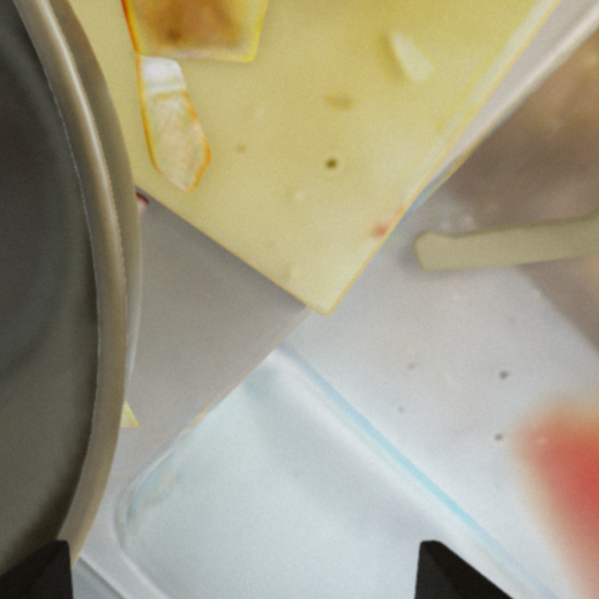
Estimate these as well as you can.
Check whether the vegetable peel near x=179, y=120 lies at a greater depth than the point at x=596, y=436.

no

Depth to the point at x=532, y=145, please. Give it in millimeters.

approx. 532mm

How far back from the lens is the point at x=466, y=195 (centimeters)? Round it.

approx. 56cm

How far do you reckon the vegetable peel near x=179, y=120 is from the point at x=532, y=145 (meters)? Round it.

approx. 0.33m

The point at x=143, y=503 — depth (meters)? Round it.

approx. 0.43m

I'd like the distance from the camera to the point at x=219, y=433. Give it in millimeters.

approx. 533mm

